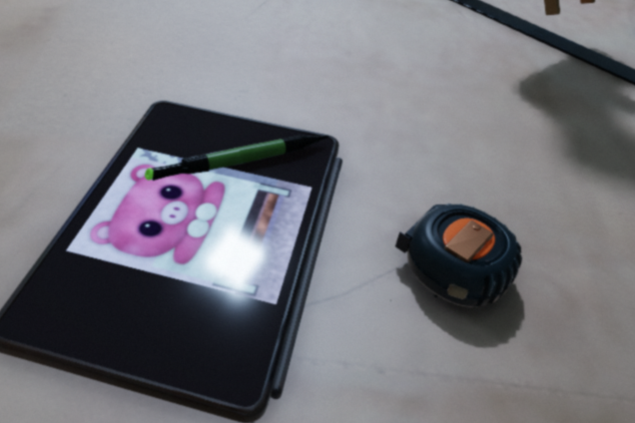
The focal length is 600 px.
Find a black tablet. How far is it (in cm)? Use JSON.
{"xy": [121, 285], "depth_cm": 37.8}
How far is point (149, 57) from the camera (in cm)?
61.5
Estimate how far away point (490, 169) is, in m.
0.52
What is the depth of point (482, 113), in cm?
58.5
